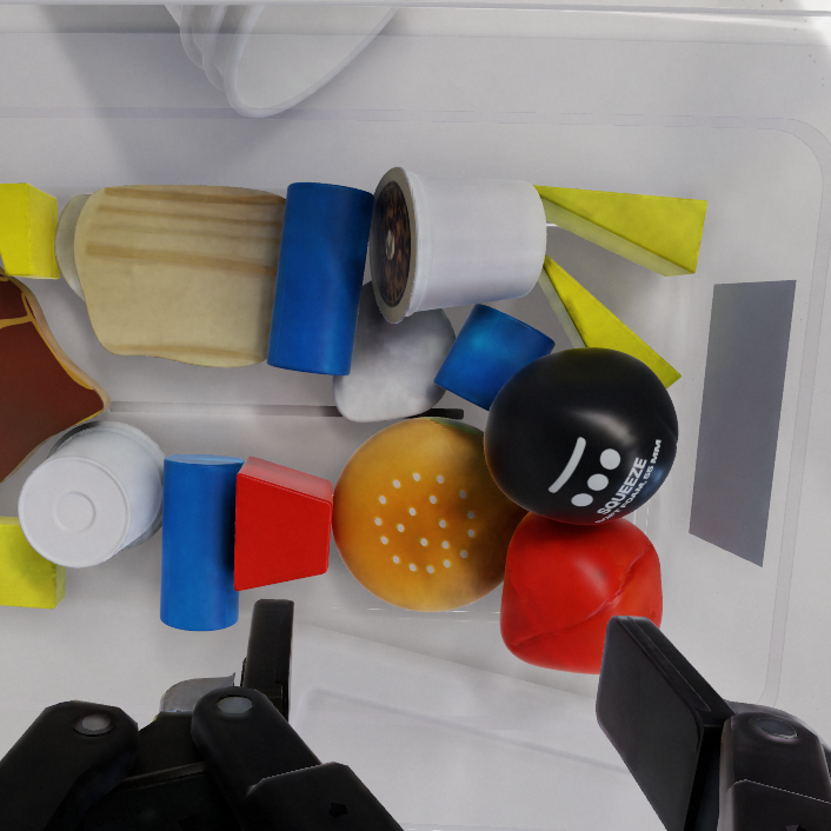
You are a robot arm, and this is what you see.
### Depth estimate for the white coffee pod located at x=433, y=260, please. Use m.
0.266 meters

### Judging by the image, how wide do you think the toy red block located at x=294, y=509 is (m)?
0.032 meters

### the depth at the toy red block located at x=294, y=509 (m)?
0.289 meters

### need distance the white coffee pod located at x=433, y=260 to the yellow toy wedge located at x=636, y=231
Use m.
0.071 meters

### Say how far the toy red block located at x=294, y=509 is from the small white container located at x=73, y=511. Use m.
0.073 meters

